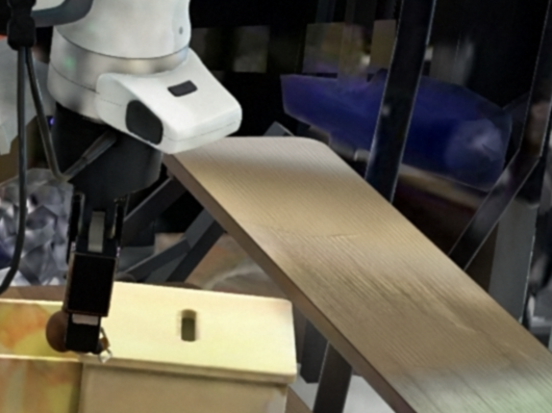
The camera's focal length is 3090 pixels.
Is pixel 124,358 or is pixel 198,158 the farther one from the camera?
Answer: pixel 198,158
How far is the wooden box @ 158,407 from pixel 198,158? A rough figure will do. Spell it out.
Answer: forty centimetres
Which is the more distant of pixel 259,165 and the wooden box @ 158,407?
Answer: pixel 259,165
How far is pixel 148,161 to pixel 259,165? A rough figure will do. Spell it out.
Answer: fifty-two centimetres
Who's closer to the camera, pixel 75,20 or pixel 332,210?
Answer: pixel 75,20
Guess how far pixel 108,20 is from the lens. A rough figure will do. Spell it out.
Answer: one hundred ninety-four centimetres
